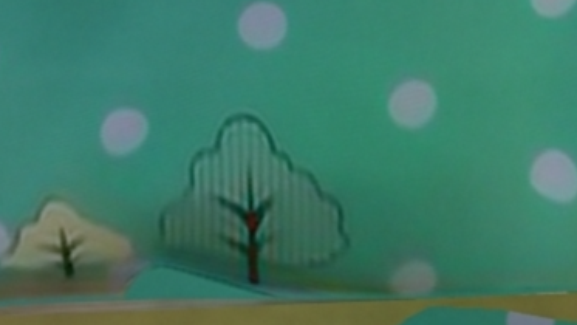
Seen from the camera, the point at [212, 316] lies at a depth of four feet.
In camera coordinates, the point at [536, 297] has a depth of four feet.
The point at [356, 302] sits four feet from the camera.
